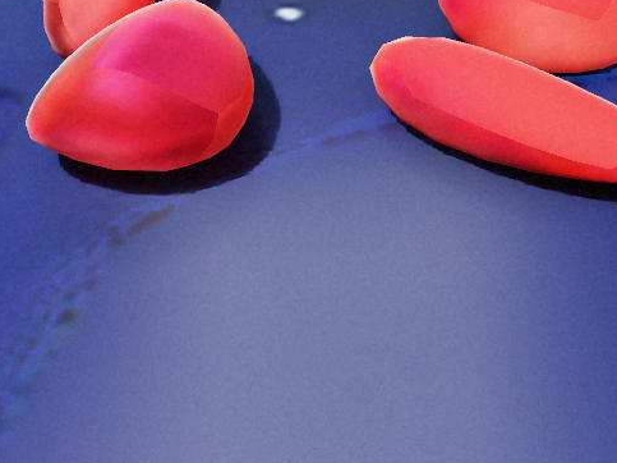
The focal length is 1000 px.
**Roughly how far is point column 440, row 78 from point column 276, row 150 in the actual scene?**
~6.2 cm

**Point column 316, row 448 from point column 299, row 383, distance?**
Approximately 2.1 cm.

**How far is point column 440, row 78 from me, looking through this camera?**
Roughly 31.5 cm.

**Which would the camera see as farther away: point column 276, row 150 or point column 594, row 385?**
Point column 276, row 150 is the more distant one.

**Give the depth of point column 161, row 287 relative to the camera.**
I'd estimate 30.9 cm.

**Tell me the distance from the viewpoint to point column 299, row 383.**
It's about 28.1 cm away.

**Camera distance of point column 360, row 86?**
Point column 360, row 86 sits about 35.9 cm away.

